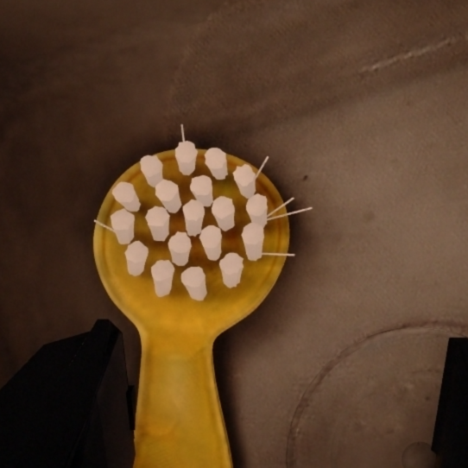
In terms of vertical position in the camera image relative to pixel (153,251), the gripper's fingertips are further down.
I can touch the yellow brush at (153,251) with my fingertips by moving 2.5 centimeters to the left, 0.2 centimeters up and 3.8 centimeters forward.
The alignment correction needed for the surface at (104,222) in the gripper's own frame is 3.5 centimeters to the left and 0.7 centimeters up.
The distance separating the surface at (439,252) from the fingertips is 6.3 centimeters.
